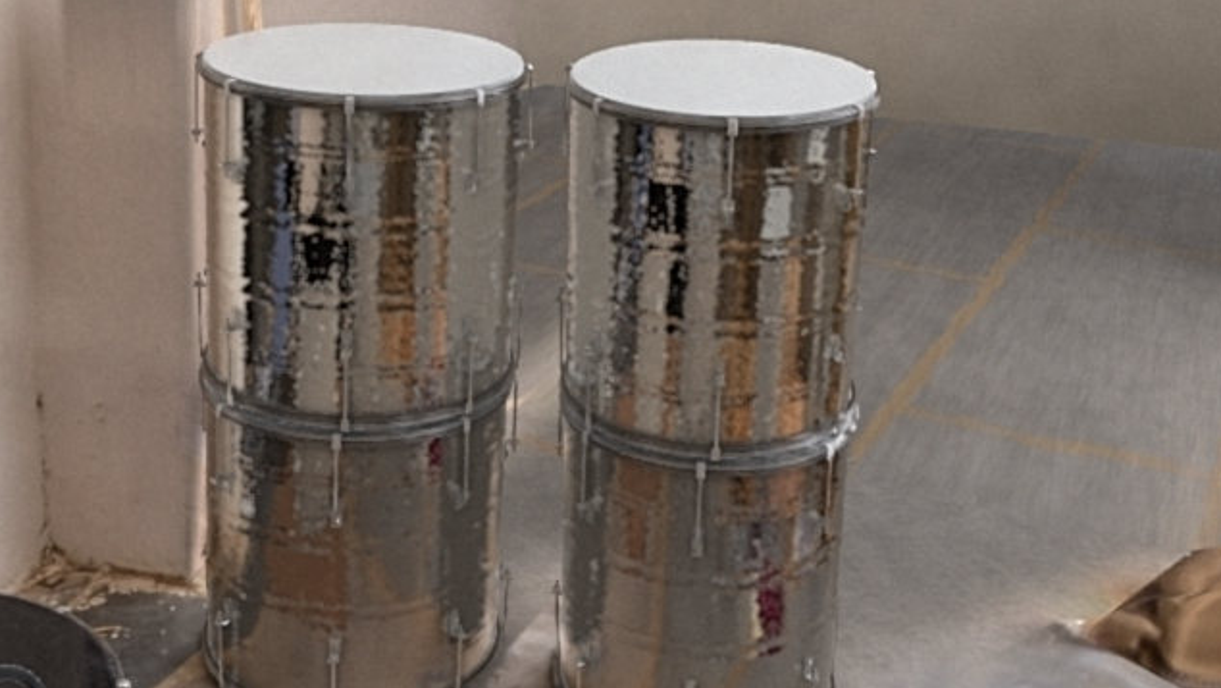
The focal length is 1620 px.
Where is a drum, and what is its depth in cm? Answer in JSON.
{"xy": [707, 153], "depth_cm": 192.7}
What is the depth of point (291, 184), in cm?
202.6
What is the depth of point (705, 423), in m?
2.035
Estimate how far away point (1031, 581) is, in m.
2.692
